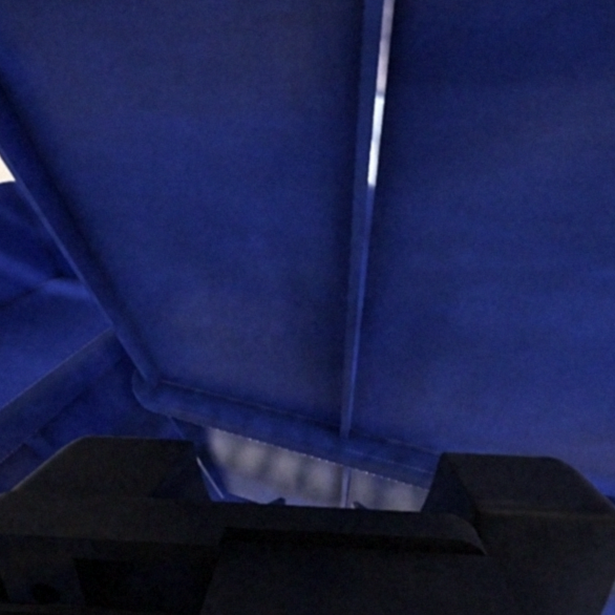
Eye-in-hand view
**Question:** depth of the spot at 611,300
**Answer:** It's about 2.8 in away.

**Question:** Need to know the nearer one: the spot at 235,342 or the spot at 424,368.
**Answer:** Pretty sure it's the spot at 424,368.

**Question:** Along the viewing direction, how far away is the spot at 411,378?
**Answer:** The depth is 4.3 in.

